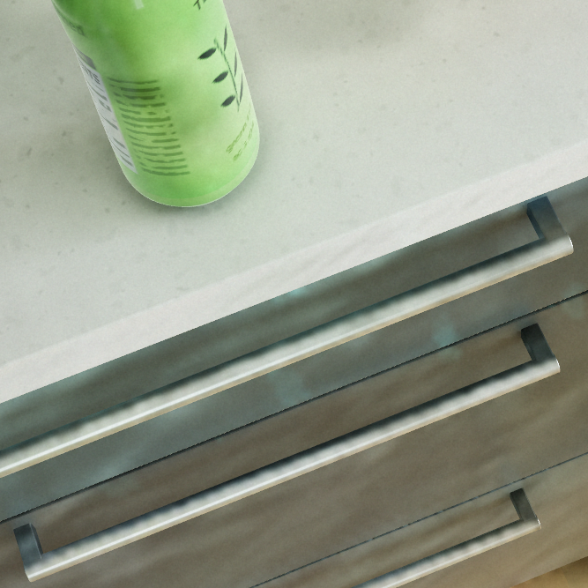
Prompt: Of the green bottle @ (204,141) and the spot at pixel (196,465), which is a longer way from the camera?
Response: The farther one is the spot at pixel (196,465).

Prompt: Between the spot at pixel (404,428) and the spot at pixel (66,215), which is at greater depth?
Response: It would be the spot at pixel (404,428).

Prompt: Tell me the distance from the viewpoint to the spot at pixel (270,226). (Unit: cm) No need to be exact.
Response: That's 72 cm.

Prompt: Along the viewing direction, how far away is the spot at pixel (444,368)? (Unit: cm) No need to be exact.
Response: 94 cm, roughly.

